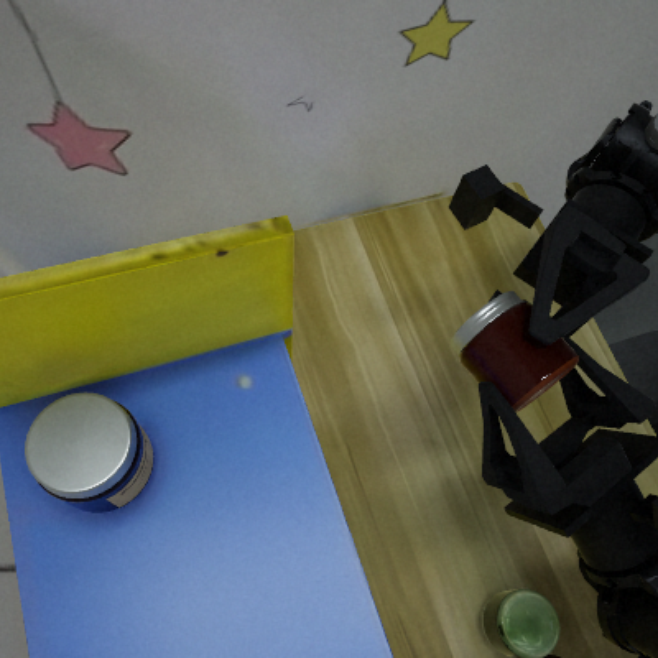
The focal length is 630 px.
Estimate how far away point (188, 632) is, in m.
0.38
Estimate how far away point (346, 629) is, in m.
0.39
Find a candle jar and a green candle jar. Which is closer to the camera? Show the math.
Candle jar: pixel (505, 369), depth ≈ 40.6 cm
Green candle jar: pixel (535, 637), depth ≈ 60.2 cm
Depths: 40.6 < 60.2
Closer: candle jar
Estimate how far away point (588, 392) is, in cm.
46.5
